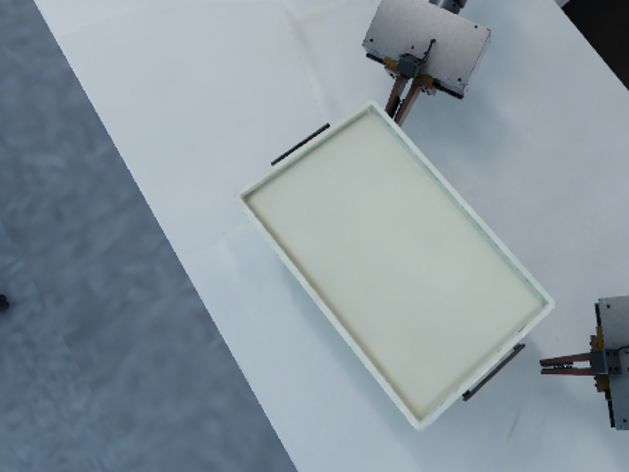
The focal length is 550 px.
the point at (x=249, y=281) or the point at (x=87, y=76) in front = The point at (x=249, y=281)
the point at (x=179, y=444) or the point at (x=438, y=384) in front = The point at (x=438, y=384)
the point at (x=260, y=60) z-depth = 883 mm
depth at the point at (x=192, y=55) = 904 mm
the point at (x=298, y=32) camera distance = 887 mm
